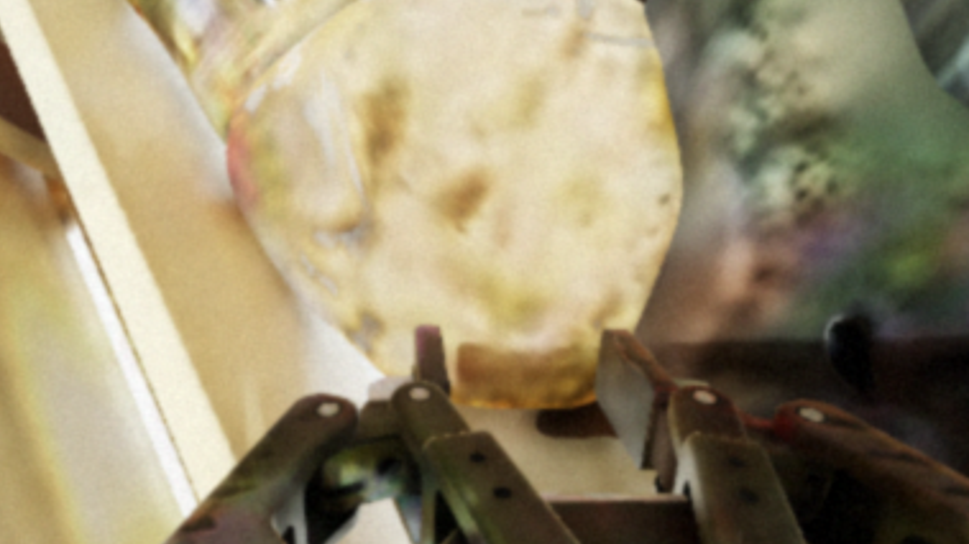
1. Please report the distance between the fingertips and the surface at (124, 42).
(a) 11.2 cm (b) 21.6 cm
(b) 21.6 cm
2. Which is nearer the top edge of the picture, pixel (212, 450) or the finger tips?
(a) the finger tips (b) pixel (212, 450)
(a) the finger tips
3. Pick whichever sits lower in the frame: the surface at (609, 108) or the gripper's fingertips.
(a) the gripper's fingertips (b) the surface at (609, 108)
(a) the gripper's fingertips
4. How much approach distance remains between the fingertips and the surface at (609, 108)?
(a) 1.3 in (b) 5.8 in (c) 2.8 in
(c) 2.8 in
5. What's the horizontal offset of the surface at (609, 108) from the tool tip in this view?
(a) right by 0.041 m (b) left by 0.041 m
(a) right by 0.041 m
